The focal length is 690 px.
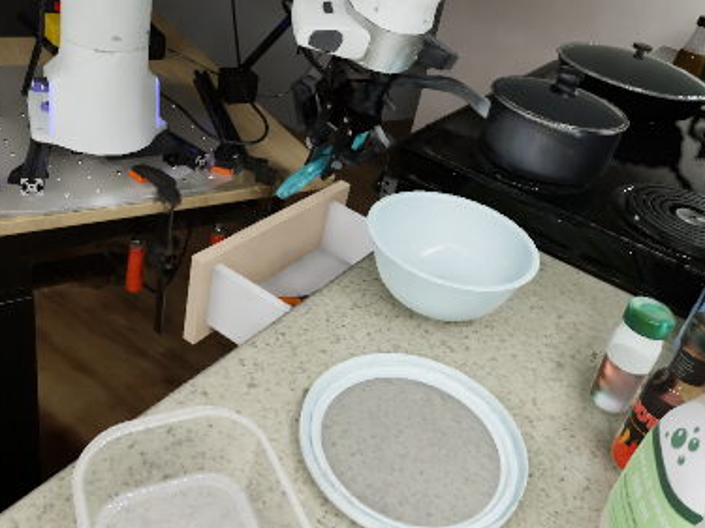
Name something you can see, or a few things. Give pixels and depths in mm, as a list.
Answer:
- round lid (459, 446): 589 mm
- bowl (467, 248): 802 mm

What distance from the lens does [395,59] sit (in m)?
0.648

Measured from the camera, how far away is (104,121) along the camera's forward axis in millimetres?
895

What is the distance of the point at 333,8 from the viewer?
64.0 centimetres

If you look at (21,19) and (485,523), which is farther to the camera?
(21,19)

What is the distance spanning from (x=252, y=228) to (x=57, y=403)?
1.008 metres

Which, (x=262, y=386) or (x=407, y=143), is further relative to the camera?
(x=407, y=143)

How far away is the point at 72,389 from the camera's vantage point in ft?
5.471

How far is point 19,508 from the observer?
475mm

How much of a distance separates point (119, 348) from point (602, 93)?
4.327 ft

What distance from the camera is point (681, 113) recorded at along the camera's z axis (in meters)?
1.238

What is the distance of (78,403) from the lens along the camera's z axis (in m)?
1.640

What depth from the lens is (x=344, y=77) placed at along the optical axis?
680 mm

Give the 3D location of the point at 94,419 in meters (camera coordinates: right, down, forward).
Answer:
(-0.594, 0.356, 1.610)

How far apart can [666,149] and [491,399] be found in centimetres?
76.5

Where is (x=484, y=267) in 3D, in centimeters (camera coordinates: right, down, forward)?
(15.0, 0.3, 78.8)

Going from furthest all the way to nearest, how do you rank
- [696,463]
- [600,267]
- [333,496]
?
[600,267]
[333,496]
[696,463]

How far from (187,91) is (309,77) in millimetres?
530
